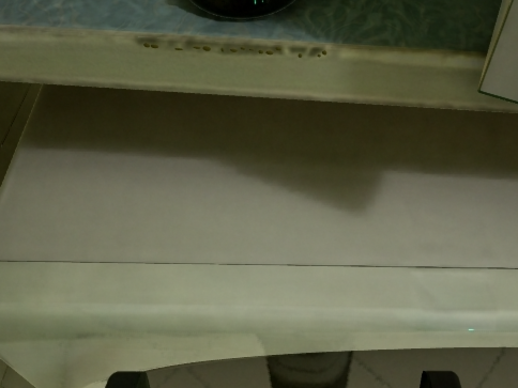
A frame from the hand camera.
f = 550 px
What's the camera's distance to the spot at 21,117? Tell me briefly. The spot at 21,117 sits 40.5 cm from the camera.
What is the Euclidean distance from the gripper fingertips to the spot at 452,286? Use a full sentence. From the fingertips, the distance to the spot at 452,286 comes to 14.8 cm.
Need to know: does aligning with the spot at 16,5 require a leftward move of the jaws? Return a boolean. True
Where does the spot at 21,117 sit, left or right, with respect to the gripper? Use a full sentence. To reach the spot at 21,117, the hand has to go left.
If the hand keeps moving straight where it points, how far until the fingertips are level with the spot at 16,5? Use a full sentence. The fingertips would come level with the spot at 16,5 after a forward move of 12.6 cm.
